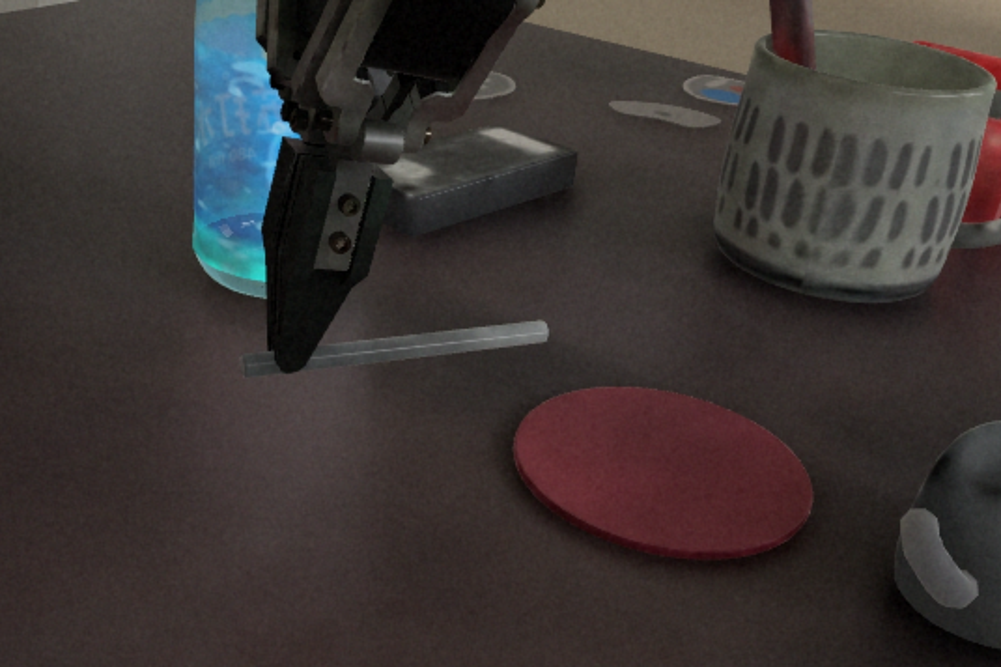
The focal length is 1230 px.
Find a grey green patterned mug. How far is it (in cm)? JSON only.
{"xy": [826, 180], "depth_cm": 48.1}
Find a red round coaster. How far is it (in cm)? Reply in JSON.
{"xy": [652, 499], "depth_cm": 35.7}
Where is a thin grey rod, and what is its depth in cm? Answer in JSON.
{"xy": [322, 354], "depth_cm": 33.1}
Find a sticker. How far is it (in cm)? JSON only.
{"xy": [719, 94], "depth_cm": 77.4}
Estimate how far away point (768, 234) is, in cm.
50.3
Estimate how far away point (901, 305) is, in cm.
50.9
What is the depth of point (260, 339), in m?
0.431
